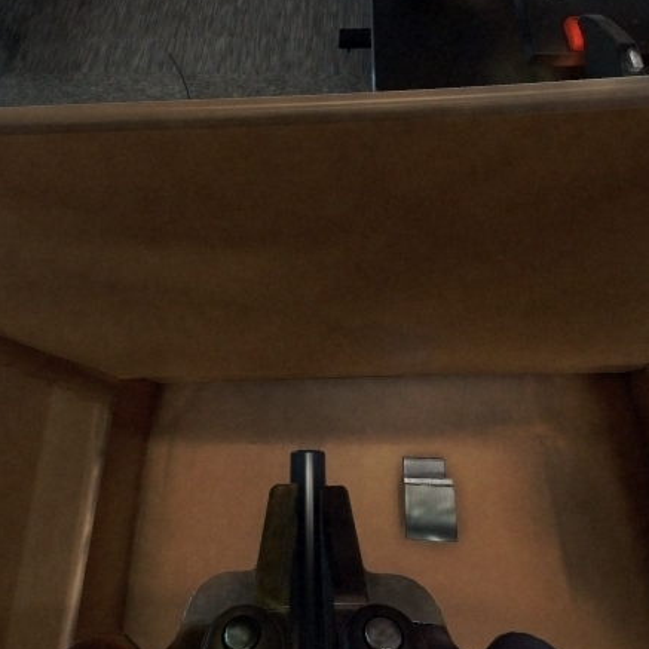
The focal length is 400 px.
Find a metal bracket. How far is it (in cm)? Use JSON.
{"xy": [426, 520], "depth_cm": 24.8}
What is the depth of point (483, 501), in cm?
26.2
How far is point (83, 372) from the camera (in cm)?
19.9
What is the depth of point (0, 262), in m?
0.11
